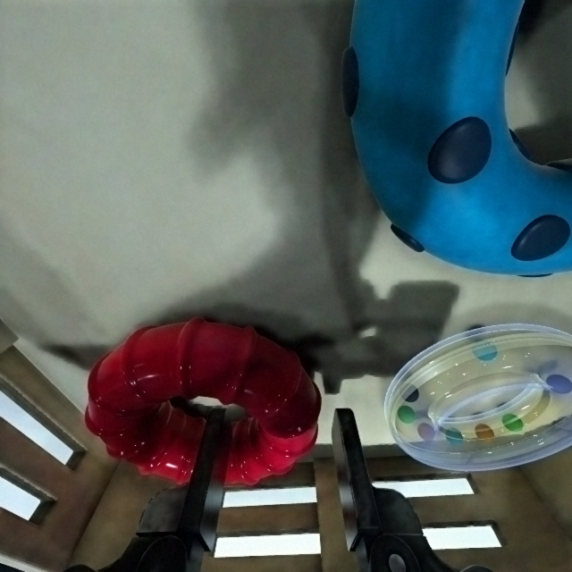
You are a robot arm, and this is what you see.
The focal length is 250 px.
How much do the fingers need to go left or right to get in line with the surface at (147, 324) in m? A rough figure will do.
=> 0.05 to the left
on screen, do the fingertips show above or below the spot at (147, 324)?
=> Below
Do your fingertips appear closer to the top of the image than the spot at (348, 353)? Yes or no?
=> No
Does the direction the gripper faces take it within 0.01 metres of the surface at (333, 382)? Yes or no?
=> No
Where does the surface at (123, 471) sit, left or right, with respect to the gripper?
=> left
